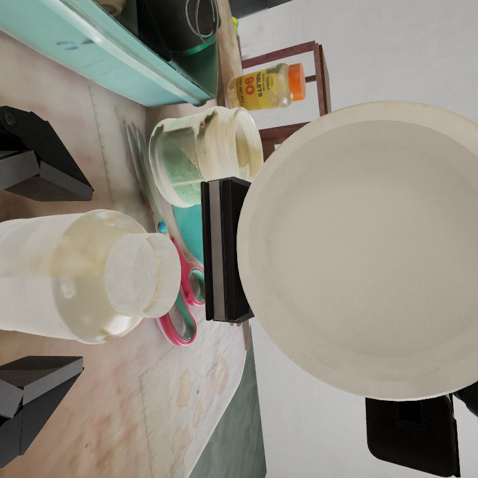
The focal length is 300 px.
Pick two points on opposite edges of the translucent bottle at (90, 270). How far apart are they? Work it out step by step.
Physical span ≈ 5.5 cm
Edge pixels: (90, 211), (90, 344)
Span in pixels = 344 - 211 = 133 px
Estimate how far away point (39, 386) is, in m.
0.109
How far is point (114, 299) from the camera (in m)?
0.117
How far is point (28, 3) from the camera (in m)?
0.145
